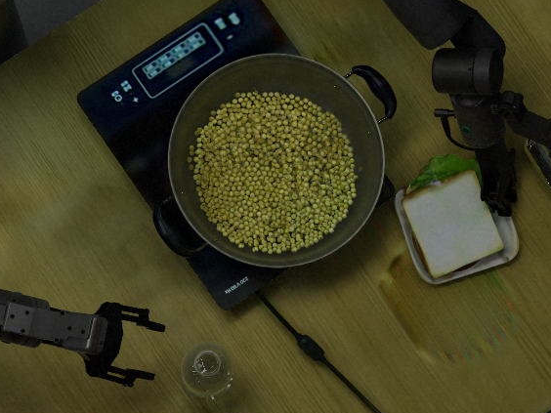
1. Does a 0.7 m opening suffice to grasp the metal pot at (191, 114) across its width?
Options: No | Yes
Yes
2. distance camera the metal pot at (191, 114)
Options: 2.37 m | 7.35 m | 4.18 m
2.37 m
